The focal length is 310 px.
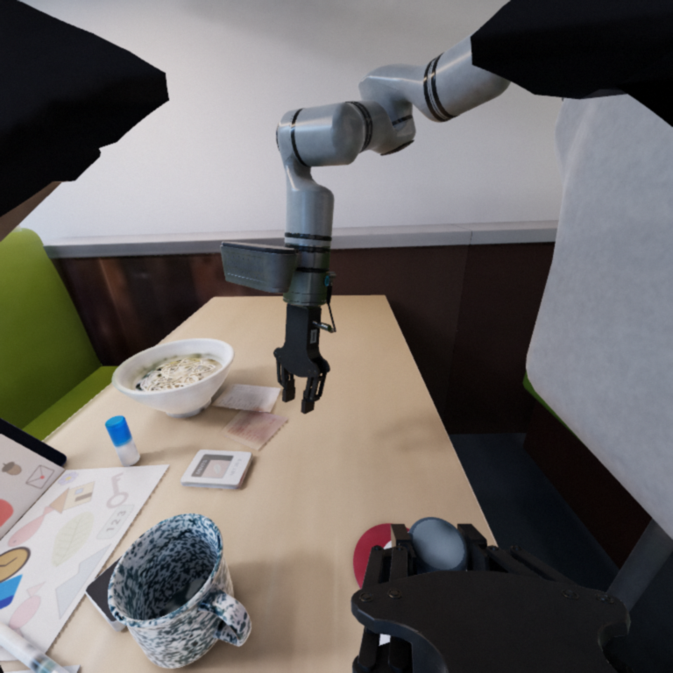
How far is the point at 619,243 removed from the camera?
173 millimetres

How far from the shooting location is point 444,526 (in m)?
0.168

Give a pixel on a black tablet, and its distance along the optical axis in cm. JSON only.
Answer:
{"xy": [45, 452], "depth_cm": 47.8}

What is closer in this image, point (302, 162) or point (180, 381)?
point (302, 162)

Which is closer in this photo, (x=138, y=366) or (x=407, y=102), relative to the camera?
(x=407, y=102)

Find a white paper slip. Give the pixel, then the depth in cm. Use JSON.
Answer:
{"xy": [263, 394], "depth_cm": 64.7}

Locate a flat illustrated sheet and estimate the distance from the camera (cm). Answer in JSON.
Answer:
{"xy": [60, 570], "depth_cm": 35.1}

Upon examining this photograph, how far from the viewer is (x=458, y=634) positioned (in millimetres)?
91

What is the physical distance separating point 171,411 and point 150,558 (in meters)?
0.290

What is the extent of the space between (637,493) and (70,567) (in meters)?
0.530

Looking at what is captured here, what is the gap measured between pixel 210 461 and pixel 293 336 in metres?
0.243

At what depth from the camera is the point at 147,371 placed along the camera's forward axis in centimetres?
61.7

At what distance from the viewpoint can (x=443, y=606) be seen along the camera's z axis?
0.336ft

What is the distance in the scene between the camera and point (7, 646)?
0.285 m

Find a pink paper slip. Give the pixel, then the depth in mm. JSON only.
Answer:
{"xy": [243, 426], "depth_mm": 561}

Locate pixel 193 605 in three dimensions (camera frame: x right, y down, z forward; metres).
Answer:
(-0.114, 0.214, 0.248)

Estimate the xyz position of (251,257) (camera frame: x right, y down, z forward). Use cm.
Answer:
(-8.1, -7.6, 29.7)

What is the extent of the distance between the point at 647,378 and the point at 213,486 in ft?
1.576

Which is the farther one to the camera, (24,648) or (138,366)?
(138,366)

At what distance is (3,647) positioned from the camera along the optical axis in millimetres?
292

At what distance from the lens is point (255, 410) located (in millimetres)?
596
